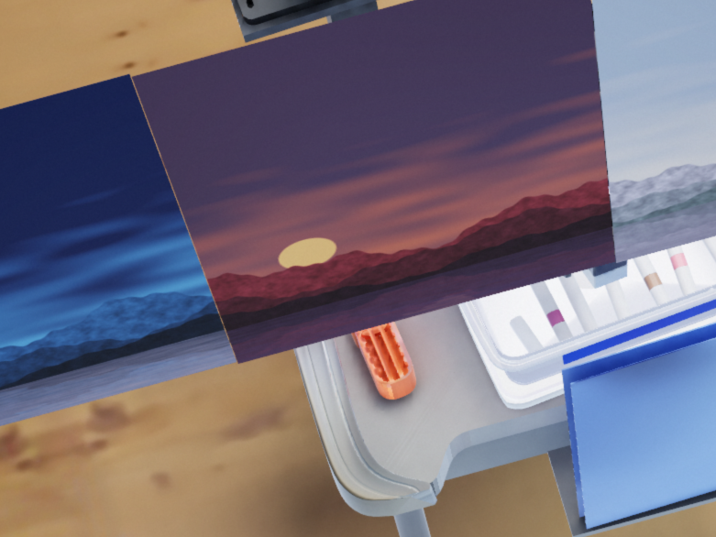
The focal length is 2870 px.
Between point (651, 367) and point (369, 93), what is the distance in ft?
1.706

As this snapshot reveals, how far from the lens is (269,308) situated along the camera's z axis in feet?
6.367

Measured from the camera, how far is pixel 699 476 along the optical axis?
7.883 ft

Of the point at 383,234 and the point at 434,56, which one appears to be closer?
the point at 434,56

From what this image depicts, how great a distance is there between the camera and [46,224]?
177.6 cm

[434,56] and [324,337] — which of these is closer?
[434,56]

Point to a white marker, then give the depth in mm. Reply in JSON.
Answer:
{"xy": [559, 332], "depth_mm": 2400}

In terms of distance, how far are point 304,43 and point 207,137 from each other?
102mm

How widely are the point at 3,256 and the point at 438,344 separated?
708 mm

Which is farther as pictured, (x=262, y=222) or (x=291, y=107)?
(x=262, y=222)

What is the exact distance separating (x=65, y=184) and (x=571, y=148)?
33.4 centimetres

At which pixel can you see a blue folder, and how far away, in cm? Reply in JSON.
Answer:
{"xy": [630, 442], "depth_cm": 229.3}

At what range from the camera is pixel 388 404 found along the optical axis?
2.419m

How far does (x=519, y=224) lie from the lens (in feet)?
6.305

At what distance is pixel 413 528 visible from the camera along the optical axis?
263.1cm

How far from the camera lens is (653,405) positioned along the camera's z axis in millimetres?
2239

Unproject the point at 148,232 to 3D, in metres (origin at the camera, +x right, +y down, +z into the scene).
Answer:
(-0.132, -0.023, 1.814)

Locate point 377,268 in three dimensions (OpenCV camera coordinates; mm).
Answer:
(13, 0, 1928)

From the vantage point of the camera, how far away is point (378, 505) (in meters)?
2.384
